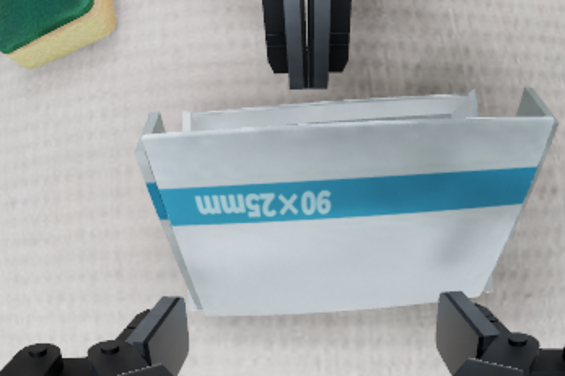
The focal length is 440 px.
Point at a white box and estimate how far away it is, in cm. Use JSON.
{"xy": [440, 191], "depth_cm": 13.2}
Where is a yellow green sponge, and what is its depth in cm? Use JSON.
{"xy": [62, 18], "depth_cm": 20.9}
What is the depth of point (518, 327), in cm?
20.6
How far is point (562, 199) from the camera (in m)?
0.216
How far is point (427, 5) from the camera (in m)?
0.236
